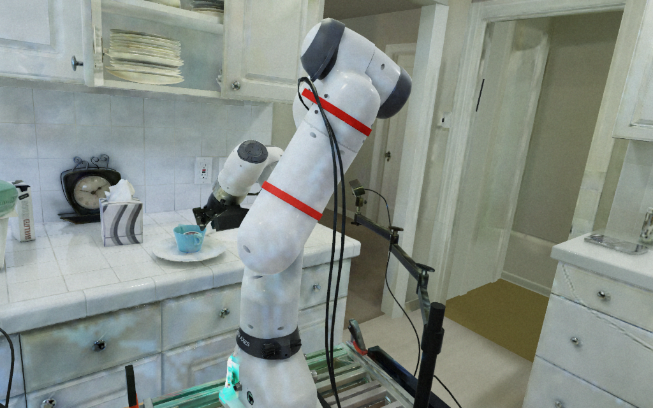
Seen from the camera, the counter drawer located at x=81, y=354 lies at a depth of 98 centimeters.
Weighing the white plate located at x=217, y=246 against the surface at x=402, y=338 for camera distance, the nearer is the white plate located at x=217, y=246.
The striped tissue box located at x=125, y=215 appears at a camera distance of 124 centimeters.
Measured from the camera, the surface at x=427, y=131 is 254 centimeters away.
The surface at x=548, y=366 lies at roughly 177 centimeters from the camera.
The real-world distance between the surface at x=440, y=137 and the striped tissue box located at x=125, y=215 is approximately 204 centimeters.
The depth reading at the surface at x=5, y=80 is 118 centimeters.
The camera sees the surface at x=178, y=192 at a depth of 166 centimeters.
